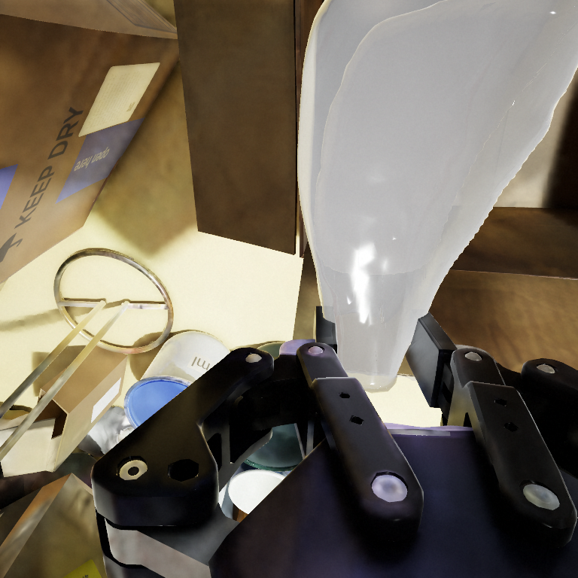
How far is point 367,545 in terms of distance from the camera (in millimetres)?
67

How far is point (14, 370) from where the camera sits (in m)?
0.535

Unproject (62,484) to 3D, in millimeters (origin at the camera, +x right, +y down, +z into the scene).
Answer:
(-246, 213, 453)

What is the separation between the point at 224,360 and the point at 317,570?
6.4cm

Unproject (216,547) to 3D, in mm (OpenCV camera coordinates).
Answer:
(-13, 46, 74)

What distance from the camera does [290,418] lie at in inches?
4.87

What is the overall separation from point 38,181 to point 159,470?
0.243m

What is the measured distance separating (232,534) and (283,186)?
202 millimetres

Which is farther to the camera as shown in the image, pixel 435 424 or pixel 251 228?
pixel 435 424

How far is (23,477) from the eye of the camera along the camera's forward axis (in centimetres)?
51.2

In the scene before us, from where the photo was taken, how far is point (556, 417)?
12.4 centimetres

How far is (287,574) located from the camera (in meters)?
0.063

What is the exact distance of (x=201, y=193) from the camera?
0.912ft

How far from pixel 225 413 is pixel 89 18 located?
217 millimetres

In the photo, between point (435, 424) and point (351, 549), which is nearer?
point (351, 549)

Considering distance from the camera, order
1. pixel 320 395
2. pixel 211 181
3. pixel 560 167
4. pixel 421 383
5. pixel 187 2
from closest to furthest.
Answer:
pixel 320 395, pixel 421 383, pixel 187 2, pixel 211 181, pixel 560 167

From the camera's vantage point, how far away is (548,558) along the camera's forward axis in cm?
6.6
